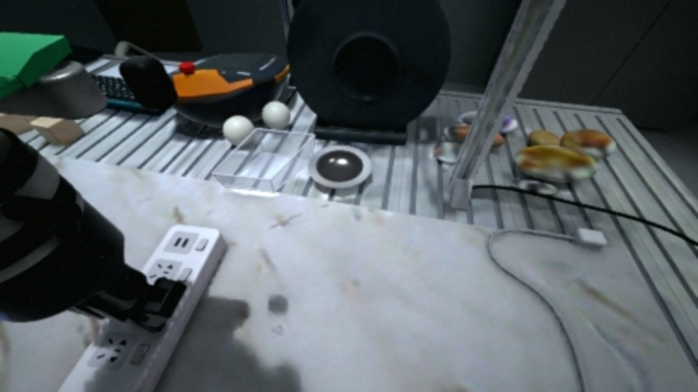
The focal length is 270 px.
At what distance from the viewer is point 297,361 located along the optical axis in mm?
289

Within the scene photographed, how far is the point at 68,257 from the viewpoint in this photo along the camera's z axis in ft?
0.509

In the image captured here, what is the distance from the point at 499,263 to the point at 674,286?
225mm

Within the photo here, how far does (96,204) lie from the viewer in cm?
42.9

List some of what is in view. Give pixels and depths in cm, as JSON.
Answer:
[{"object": "open-top rectangular container", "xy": [261, 154], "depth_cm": 50.8}, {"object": "power strip cable", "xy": [599, 242], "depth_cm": 37.2}, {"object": "small dish", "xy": [322, 166], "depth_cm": 48.0}]

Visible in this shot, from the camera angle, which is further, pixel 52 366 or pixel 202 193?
pixel 202 193

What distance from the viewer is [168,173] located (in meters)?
0.480

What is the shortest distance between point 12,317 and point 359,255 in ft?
0.997

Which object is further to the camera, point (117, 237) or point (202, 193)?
point (202, 193)

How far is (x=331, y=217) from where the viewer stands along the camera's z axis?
0.418m

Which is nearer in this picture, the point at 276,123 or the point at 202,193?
the point at 202,193

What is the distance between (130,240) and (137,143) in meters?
0.251

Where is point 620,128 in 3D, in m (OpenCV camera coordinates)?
(0.600, -0.149, 0.587)

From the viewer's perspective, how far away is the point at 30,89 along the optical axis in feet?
0.453

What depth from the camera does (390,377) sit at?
0.280 meters

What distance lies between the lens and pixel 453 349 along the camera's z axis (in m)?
0.298

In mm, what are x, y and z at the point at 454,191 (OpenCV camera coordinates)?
(170, -8, 427)

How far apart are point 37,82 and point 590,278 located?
554 millimetres
